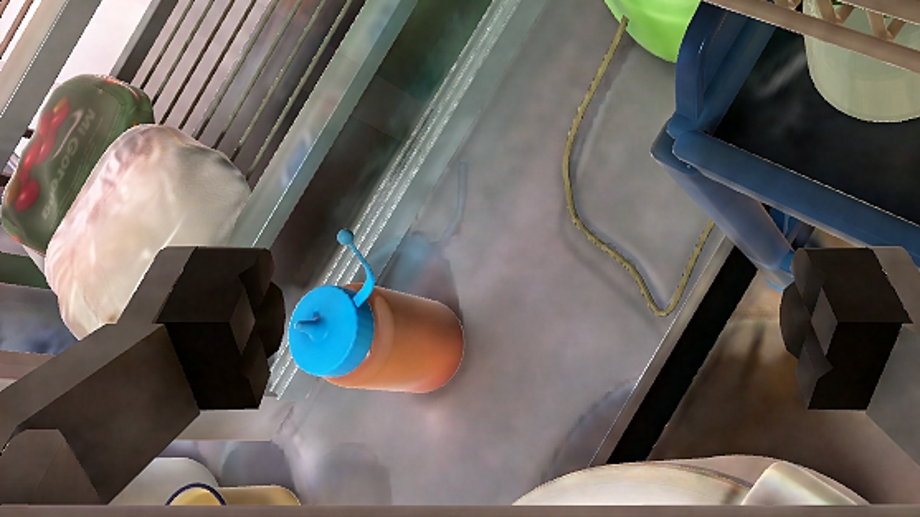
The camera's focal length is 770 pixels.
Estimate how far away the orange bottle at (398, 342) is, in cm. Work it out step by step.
Actual span: about 6.8 cm
Edges: (387, 389), (411, 295)
Apparent span = sqrt((411 - 387)^2 + (389 - 295)^2) = 97 px
Depth = focal length * actual span / apparent span = 770 * 6.8 / 97 = 54.0 cm
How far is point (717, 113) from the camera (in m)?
0.33
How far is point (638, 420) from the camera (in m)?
0.61
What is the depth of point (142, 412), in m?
0.10
